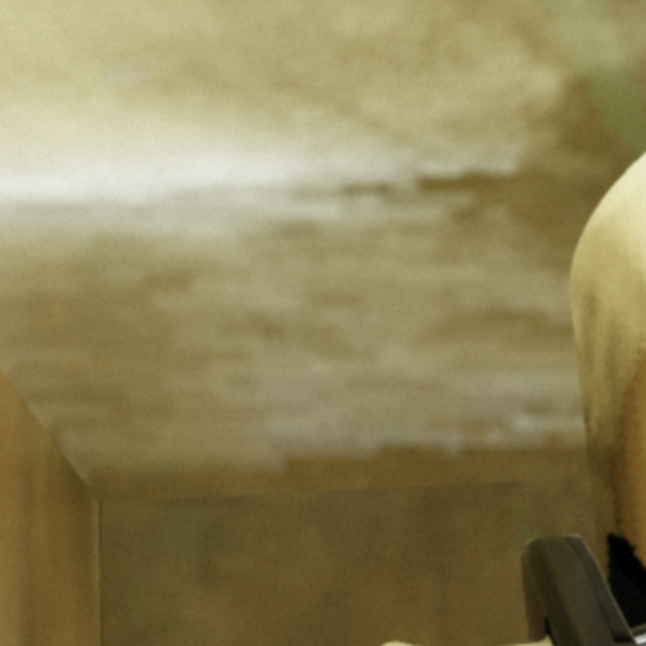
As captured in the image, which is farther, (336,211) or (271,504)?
(271,504)

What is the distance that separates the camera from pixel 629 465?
14.7 centimetres

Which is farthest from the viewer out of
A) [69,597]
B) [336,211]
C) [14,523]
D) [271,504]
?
[271,504]

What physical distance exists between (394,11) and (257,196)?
0.188ft

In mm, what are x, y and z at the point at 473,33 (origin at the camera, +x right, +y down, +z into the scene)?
(19, -37, 164)

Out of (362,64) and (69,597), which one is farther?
(69,597)

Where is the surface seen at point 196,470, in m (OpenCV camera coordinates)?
(-0.042, 0.048, 0.415)

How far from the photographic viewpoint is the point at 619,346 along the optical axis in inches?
5.94

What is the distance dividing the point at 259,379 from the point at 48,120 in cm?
14.3

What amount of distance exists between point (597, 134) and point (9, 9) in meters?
0.090

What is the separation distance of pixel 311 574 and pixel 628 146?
0.946ft

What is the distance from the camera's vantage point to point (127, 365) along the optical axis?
11.67 inches

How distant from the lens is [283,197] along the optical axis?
0.689 ft

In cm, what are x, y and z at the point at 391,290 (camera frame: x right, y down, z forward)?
(1.4, -0.7, 25.7)

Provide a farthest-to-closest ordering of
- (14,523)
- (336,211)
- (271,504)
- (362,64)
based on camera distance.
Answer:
(271,504) > (14,523) > (336,211) > (362,64)

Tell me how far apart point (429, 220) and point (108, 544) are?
27.2cm

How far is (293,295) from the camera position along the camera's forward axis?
256mm

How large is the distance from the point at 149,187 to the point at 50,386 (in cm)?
11.9

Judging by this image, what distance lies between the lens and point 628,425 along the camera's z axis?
0.484 ft

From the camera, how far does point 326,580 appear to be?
1.495 ft

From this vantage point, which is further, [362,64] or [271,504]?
[271,504]

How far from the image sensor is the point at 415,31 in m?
0.163

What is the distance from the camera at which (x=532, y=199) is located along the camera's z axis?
21.7 cm
